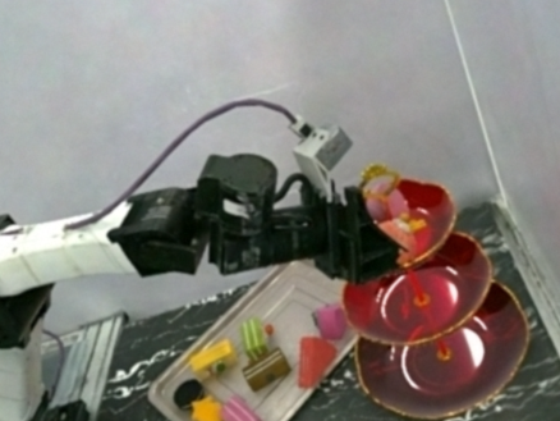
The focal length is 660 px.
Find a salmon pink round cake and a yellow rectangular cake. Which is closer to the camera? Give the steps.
Salmon pink round cake: pixel (396, 232), depth ~ 71.4 cm
Yellow rectangular cake: pixel (209, 360), depth ~ 101.7 cm
Comparison: 71.4 < 101.7
Closer: salmon pink round cake
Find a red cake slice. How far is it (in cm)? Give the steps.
Position in the image: (310, 366)
Opposite edges: (317, 380), (318, 338)
Span in the image = sqrt((318 - 317)**2 + (380 - 338)**2) = 42 px
Actual span ~ 5.7 cm
Distance from the camera = focal length * actual span / span in the image = 660 * 5.7 / 42 = 89.6 cm
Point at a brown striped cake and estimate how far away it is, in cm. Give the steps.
Position in the image: (275, 366)
Opposite edges: (245, 380), (286, 357)
Span in the image = sqrt((286 - 245)**2 + (380 - 357)**2) = 47 px
Actual span ~ 6.8 cm
Distance from the camera = focal length * actual span / span in the image = 660 * 6.8 / 47 = 95.5 cm
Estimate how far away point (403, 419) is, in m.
0.846
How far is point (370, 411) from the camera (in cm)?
87.3
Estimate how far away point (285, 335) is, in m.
1.039
